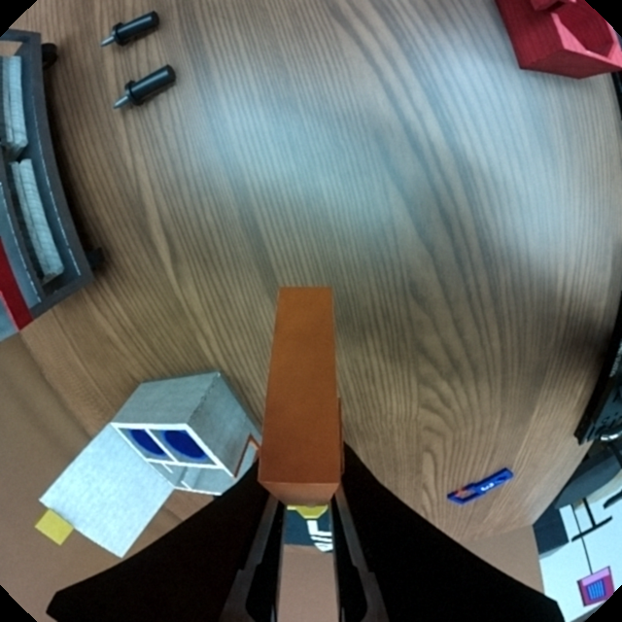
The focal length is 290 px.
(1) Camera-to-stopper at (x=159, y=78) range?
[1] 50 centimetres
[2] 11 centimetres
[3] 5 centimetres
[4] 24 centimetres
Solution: 2
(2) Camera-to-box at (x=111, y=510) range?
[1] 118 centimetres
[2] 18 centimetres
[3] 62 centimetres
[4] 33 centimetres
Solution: 2
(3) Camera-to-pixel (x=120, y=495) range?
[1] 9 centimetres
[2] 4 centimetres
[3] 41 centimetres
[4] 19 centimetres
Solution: 4
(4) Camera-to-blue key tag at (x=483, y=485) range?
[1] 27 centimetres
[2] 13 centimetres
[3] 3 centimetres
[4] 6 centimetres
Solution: 1
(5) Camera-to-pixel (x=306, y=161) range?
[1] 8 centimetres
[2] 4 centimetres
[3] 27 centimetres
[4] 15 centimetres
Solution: 4
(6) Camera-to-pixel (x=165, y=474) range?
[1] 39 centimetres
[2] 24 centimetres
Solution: 2
